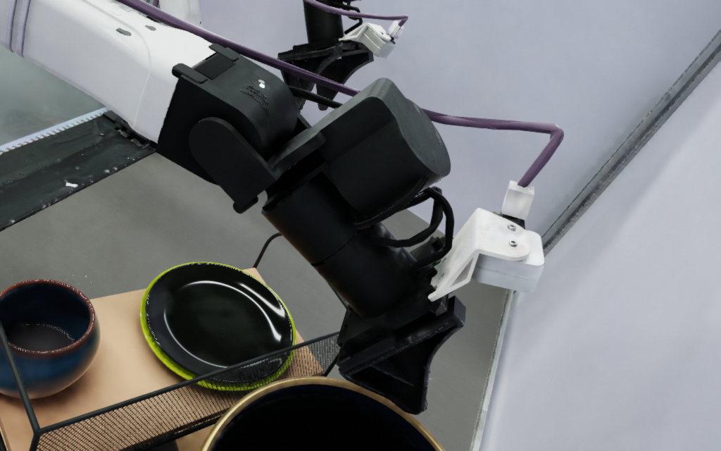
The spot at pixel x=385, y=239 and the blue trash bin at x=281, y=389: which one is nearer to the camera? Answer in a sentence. The spot at pixel x=385, y=239 is the nearer one.
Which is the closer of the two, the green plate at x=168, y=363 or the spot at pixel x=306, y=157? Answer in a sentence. The spot at pixel x=306, y=157 is closer.
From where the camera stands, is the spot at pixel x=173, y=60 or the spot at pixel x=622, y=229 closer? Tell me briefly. Closer: the spot at pixel x=173, y=60
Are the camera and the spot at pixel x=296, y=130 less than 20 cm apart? no
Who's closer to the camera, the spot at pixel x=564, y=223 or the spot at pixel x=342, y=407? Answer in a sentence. It's the spot at pixel x=342, y=407.
